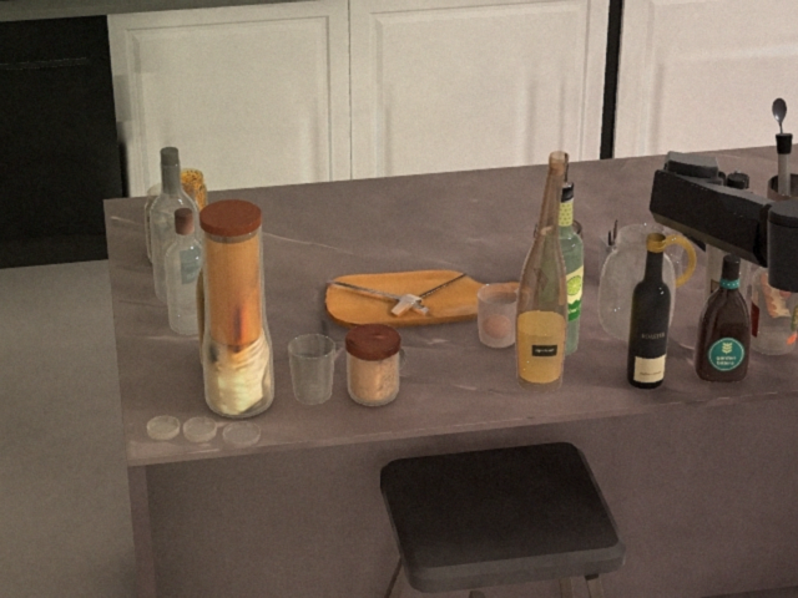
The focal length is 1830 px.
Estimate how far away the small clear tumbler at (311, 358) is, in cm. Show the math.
Actual size ~ 11.6 cm
Opposite edges: (311, 333), (311, 404)
Size in the image = 404 - 333 = 71 px
Distance = focal length * actual size / size in the image = 1830 * 11.6 / 71 = 299.0 cm
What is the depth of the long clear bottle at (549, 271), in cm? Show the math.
Actual size ~ 7.1 cm
Opposite edges: (521, 271), (566, 271)
Size in the image = 566 - 521 = 45 px
Distance = focal length * actual size / size in the image = 1830 * 7.1 / 45 = 288.7 cm
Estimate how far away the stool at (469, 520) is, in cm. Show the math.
Actual size ~ 41.2 cm
Opposite edges: (389, 520), (614, 520)
Size in the image = 614 - 389 = 225 px
Distance = focal length * actual size / size in the image = 1830 * 41.2 / 225 = 335.1 cm
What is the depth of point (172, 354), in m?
3.116
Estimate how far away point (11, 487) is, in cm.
426.7
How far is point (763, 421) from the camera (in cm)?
371.8
